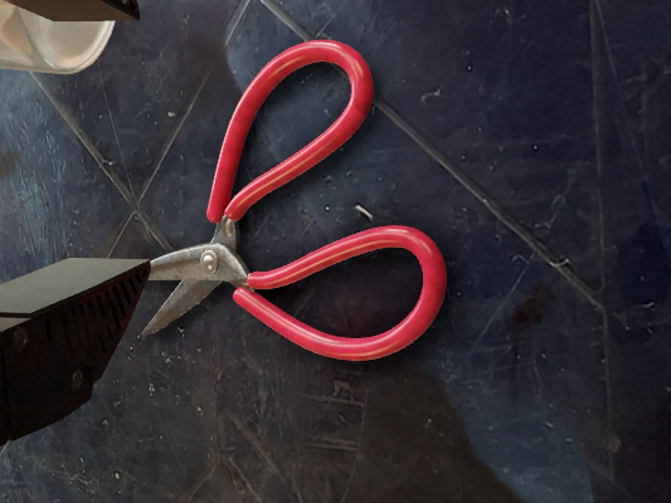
* **which farther the red handled scissors at (x=202, y=264) vs pixel (x=5, y=323):** red handled scissors at (x=202, y=264)
* **which farther pixel (x=285, y=167) vs pixel (x=168, y=315):** pixel (x=168, y=315)
* **which farther pixel (x=304, y=159) vs pixel (x=203, y=291):** pixel (x=203, y=291)
* **distance from camera to pixel (x=273, y=81) (cm):** 25.9
* **camera depth of pixel (x=332, y=132) (cm):** 24.1
* **Euclidean pixel (x=5, y=323)–the red handled scissors at (x=202, y=264) (cm):** 15.5
